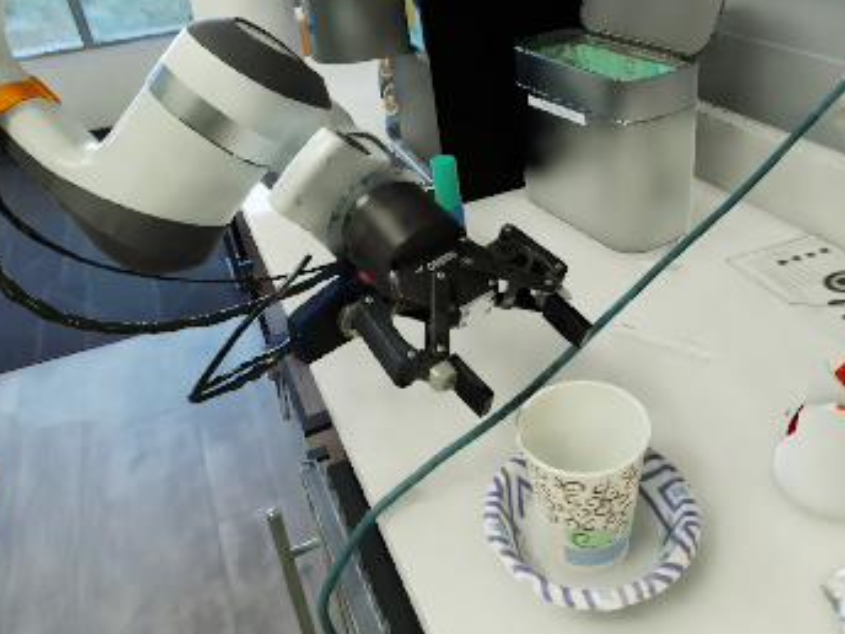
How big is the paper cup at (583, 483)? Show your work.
True span ≈ 13.0 cm
Edges: (583, 381), (583, 574)
Apparent span = 574 − 381 = 193 px
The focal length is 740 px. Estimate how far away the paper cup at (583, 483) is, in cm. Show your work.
Distance = focal length × true span ÷ apparent span = 740 × 13.0 ÷ 193 = 49.8 cm
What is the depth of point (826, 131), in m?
0.853
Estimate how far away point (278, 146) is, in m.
0.514
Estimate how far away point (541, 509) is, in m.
0.494
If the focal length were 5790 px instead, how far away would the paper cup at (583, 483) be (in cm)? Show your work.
Distance = focal length × true span ÷ apparent span = 5790 × 13.0 ÷ 193 = 390.0 cm
